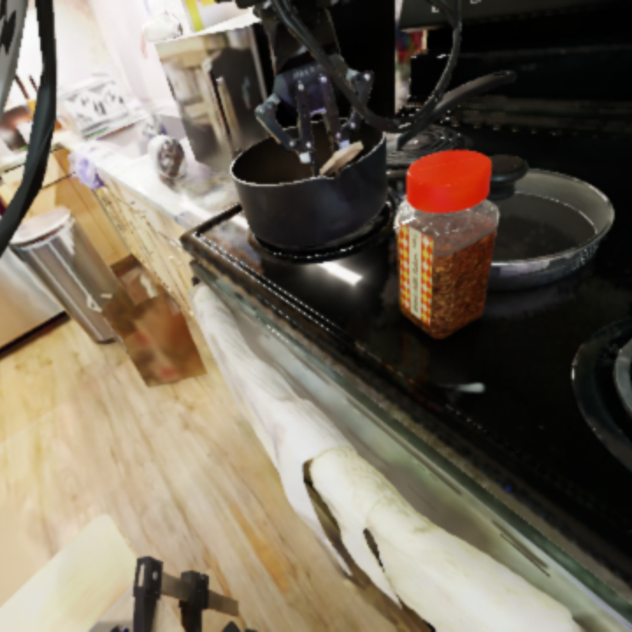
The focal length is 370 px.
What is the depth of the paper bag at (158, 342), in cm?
162.2
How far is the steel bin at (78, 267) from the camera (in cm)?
172.3
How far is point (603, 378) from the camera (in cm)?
28.0
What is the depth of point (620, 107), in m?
0.51
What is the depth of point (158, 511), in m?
1.23
